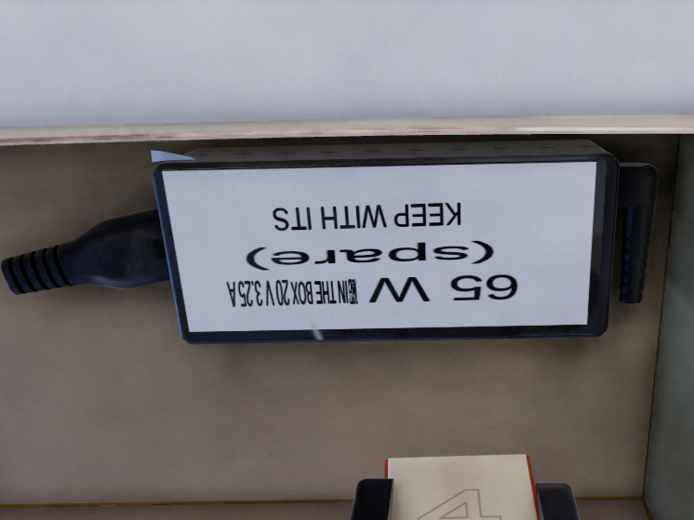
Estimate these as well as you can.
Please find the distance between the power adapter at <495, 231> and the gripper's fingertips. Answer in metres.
about 0.067 m

